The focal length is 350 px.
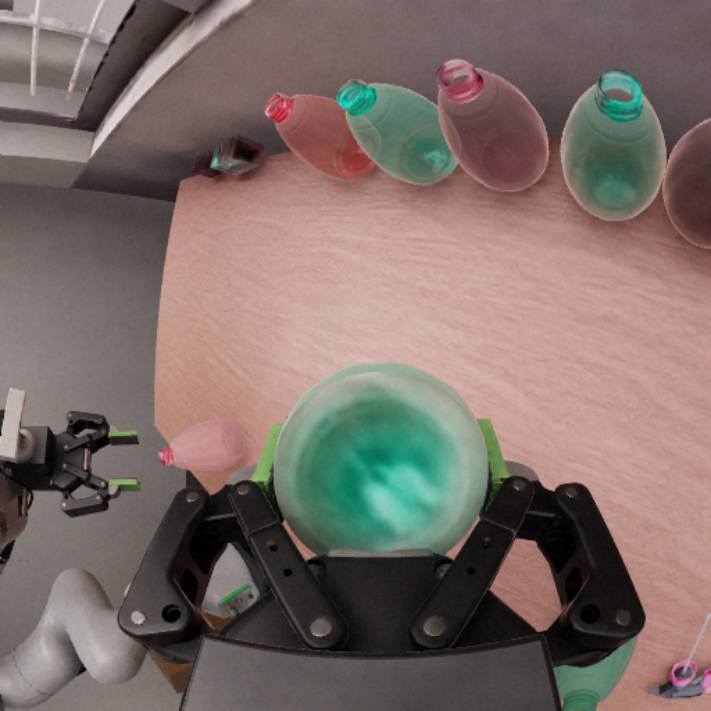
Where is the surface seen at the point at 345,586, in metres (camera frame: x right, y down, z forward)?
(-0.003, 0.061, 0.080)

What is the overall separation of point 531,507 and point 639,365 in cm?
21.3

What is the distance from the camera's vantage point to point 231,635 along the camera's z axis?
65 millimetres

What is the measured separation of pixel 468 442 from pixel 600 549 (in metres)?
0.055

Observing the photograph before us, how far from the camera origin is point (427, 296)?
13.28 inches

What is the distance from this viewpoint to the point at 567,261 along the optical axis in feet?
0.829

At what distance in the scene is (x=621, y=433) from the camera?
23.1 centimetres

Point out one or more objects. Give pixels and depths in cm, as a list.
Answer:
- pink empty bottle (511,161): 21.4 cm
- small block (236,161): 46.3 cm
- teal empty bottle (367,492): 11.3 cm
- window (129,57): 34.8 cm

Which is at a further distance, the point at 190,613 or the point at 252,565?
the point at 252,565

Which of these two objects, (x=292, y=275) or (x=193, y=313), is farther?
(x=193, y=313)

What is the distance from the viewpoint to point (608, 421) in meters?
0.238

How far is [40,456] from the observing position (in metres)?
0.280

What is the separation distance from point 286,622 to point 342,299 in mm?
357

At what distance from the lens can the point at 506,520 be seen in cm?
9.1

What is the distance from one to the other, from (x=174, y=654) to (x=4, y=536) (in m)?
0.493

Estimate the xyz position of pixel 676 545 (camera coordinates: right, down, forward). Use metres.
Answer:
(0.287, 0.169, 0.189)

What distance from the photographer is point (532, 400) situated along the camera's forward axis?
0.920 feet

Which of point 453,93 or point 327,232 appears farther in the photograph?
point 327,232
